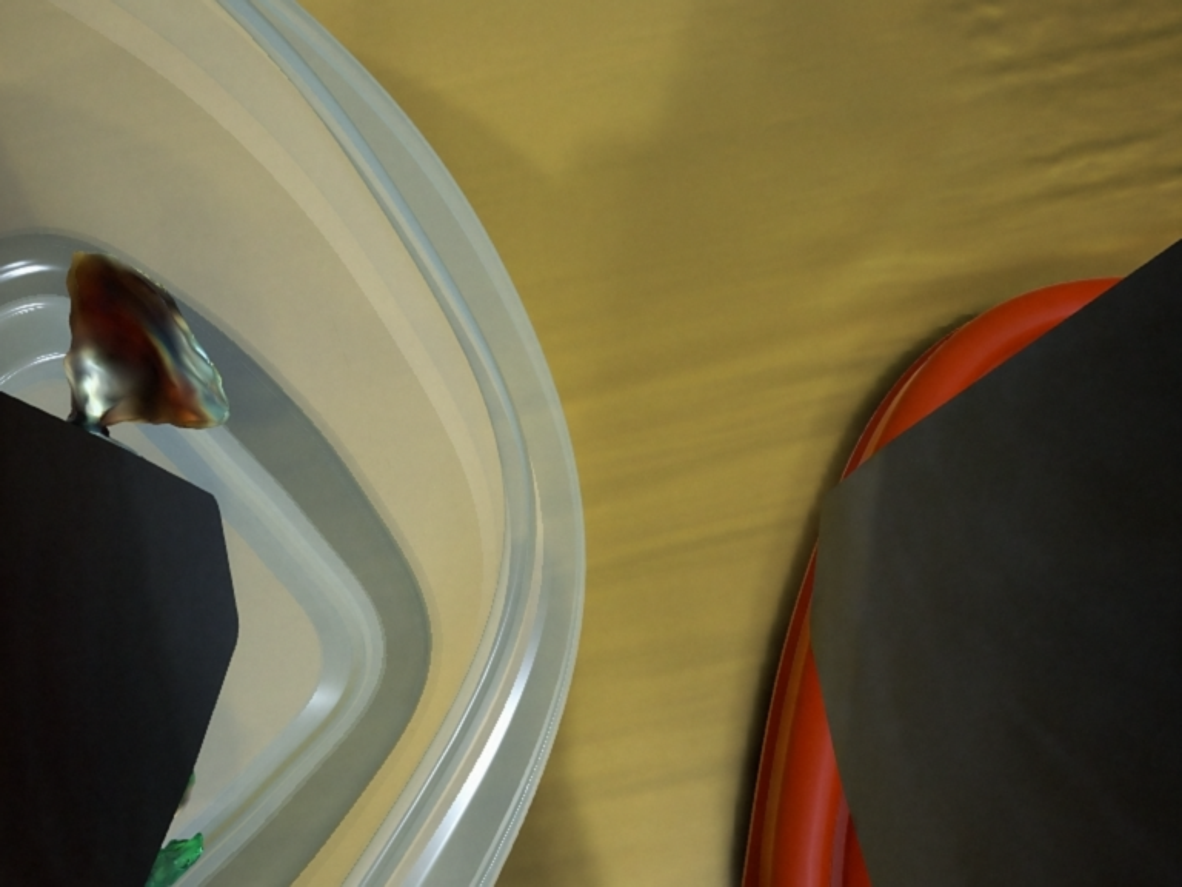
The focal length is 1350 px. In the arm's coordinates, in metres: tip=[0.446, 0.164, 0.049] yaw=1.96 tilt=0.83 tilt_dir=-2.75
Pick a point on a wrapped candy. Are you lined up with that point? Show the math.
Wrapped candy: pixel (140, 344)
Where the gripper would land if lowered straight down: (527, 582)
Offset right in the image: about -0.046 m
Offset up in the image: about 0.034 m
Image right, in the arm's axes = (cos(yaw), sin(yaw)) = (cos(1.96), sin(1.96)) = (-0.379, 0.925)
Image up, in the arm's axes = (-sin(yaw), cos(yaw)) = (-0.925, -0.379)
Move = offset right * image right + offset up * image up = -0.046 * (-0.379, 0.925) + 0.034 * (-0.925, -0.379) = (-0.014, -0.055) m
New position = tip + move = (0.446, 0.164) + (-0.014, -0.055) = (0.432, 0.109) m
Length of the move = sqrt((-0.014)^2 + (-0.055)^2) = 0.057 m
Lined up (within 0.02 m)? 0.057 >= 0.02, so no
